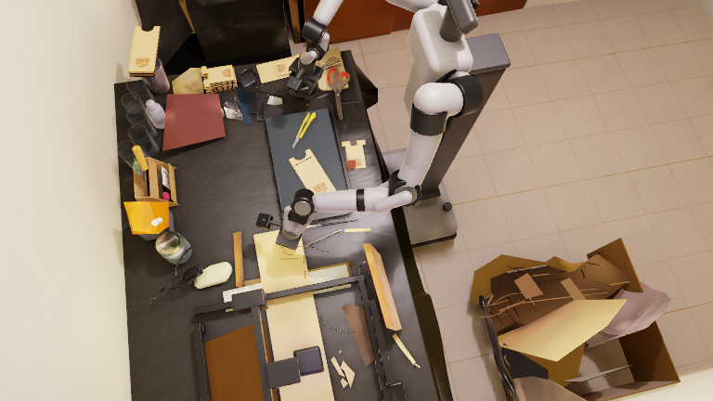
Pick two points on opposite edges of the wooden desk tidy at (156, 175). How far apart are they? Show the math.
Actual size ≈ 13.8 cm
Edges: (133, 177), (174, 175)
Size in pixels = √((174 - 133)² + (177 - 175)²) = 41 px
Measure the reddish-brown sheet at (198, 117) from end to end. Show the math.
Actual size ≈ 19.7 cm
Edges: (164, 123), (221, 114)
Size in pixels = √((221 - 164)² + (123 - 114)²) = 58 px
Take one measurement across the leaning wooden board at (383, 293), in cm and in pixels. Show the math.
Actual size ≈ 26.4 cm
Edges: (369, 243), (394, 330)
Size in pixels = √((394 - 369)² + (330 - 243)²) = 91 px
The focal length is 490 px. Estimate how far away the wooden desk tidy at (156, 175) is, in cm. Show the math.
Distance from the camera = focal length · actual size / size in pixels = 490 · 13.8 / 41 = 164.9 cm
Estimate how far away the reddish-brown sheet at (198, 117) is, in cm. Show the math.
Distance from the camera = focal length · actual size / size in pixels = 490 · 19.7 / 58 = 166.4 cm
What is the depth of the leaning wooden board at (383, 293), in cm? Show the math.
Distance from the camera = focal length · actual size / size in pixels = 490 · 26.4 / 91 = 142.2 cm
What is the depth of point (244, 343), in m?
1.508
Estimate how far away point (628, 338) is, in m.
2.245
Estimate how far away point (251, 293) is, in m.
1.455
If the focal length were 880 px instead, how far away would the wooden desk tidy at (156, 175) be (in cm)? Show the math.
Distance from the camera = focal length · actual size / size in pixels = 880 · 13.8 / 41 = 296.2 cm
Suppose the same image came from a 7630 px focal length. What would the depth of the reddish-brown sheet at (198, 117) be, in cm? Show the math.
Distance from the camera = focal length · actual size / size in pixels = 7630 · 19.7 / 58 = 2591.6 cm
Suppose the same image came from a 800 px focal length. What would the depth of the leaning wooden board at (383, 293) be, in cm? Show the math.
Distance from the camera = focal length · actual size / size in pixels = 800 · 26.4 / 91 = 232.1 cm
